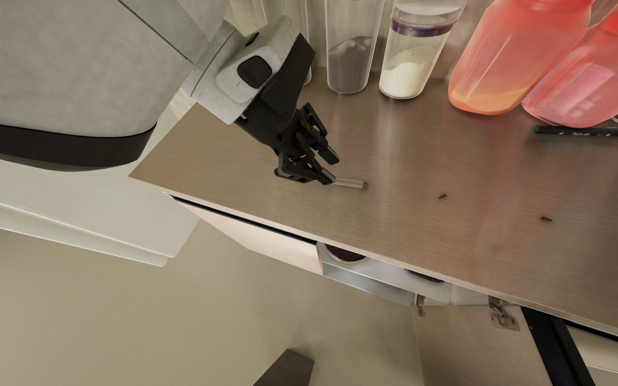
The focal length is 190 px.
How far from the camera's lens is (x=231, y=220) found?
50.7 centimetres

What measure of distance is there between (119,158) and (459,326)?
75.1 cm

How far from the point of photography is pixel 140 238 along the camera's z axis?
0.952 m

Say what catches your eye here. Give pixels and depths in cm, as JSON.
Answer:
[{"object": "cabinet door", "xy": [263, 240], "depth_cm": 60.4}, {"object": "black marker pen", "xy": [573, 131], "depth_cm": 36.8}, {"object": "large red plastic jar", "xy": [509, 30], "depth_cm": 30.6}]

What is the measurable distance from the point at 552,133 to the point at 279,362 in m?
1.025

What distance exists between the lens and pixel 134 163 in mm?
849

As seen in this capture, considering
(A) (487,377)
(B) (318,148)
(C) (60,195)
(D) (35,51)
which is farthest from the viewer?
(C) (60,195)

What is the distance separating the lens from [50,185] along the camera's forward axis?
2.078 ft

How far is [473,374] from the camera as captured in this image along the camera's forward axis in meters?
0.462

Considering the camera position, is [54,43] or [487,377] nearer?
[54,43]

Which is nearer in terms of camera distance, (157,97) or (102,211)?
(157,97)

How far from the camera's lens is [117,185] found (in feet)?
2.650

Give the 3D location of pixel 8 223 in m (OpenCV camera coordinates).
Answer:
(-0.888, 0.089, 0.573)

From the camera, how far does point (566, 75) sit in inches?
13.27

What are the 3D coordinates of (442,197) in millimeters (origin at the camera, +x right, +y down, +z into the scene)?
(228, 8, 333)

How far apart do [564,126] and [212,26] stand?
1.992 ft

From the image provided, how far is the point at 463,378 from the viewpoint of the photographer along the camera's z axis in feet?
1.624

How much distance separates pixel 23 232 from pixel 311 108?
97.9 cm
